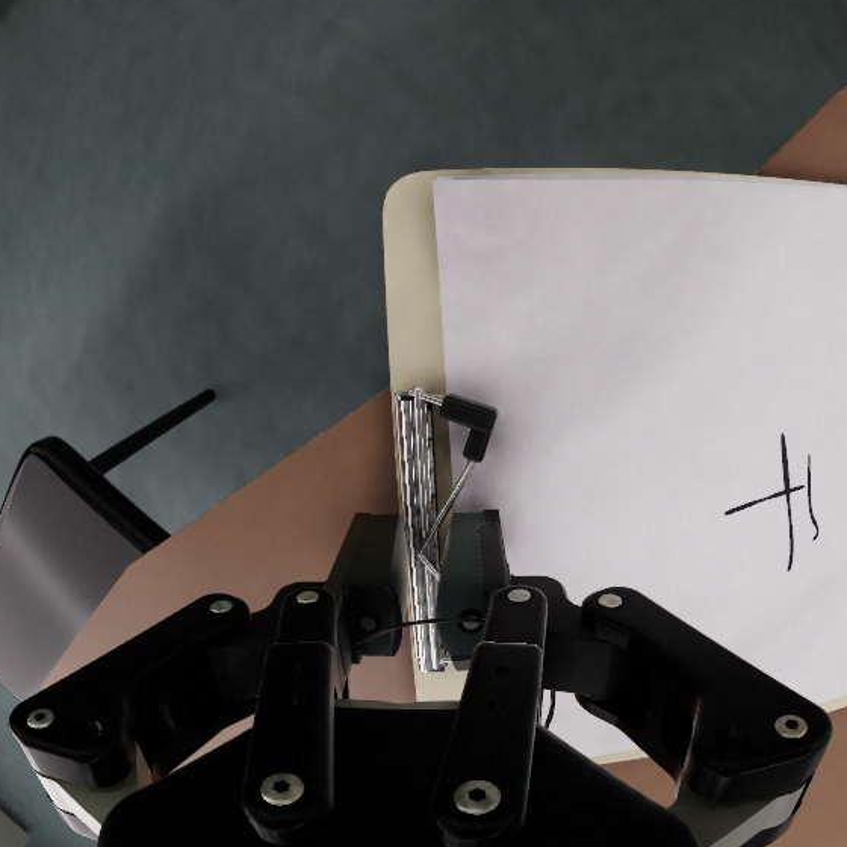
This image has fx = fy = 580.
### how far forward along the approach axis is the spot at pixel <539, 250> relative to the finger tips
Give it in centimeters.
0.5cm

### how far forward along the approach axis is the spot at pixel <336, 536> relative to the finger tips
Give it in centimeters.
1.2cm

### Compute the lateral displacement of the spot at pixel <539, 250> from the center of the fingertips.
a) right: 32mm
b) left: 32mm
a

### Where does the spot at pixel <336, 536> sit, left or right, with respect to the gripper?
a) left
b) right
a

